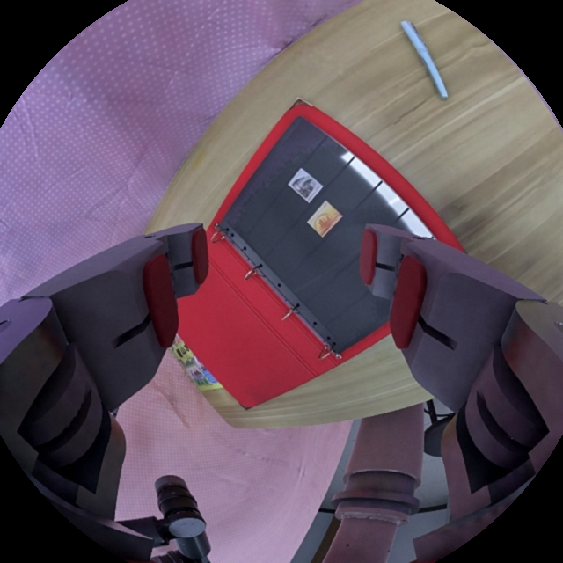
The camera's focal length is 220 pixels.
In this picture, how far from the camera is the yellow picture book near (205, 376)? In millimetres, please.
=> 523 mm.
pixel (325, 116) further from lens than pixel (352, 320)
Answer yes or no.
=> No.
In this image, which is closer: the light blue pen near (442, 92) or pixel (396, 359)?
=> The light blue pen near (442, 92).
Report the depth value at pixel (179, 350). In millimetres, please.
=> 542 mm.
